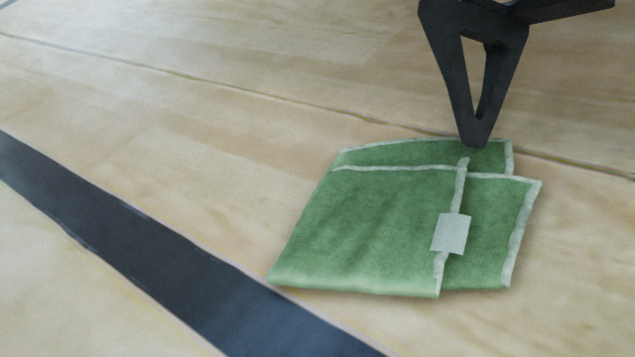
Q: Which object lies further away from the lens, point (x=526, y=65) or the green cloth @ (x=403, y=213)? Tell me briefly.
A: Point (x=526, y=65) is further.
Q: Given point (x=97, y=112) and point (x=232, y=217), return the one closer to the camera. Tell me briefly.
A: Point (x=232, y=217) is nearer.
Q: Point (x=297, y=69) closer than point (x=158, y=270)?
A: no
Q: For the log: distance between point (x=526, y=65) and point (x=297, y=69)? Round it. Tell me briefly.
A: roughly 0.18 metres
Q: is point (x=512, y=37) further away than 0.4 metres from cam
A: no
Q: I want to know how far point (x=243, y=173) is from the camera. Round it. Tell me briefly.
A: The depth is 0.36 metres.
Q: Point (x=158, y=270) and the green cloth @ (x=403, y=213): distance? Round it. Tell me briefly.
A: It's about 0.14 metres.
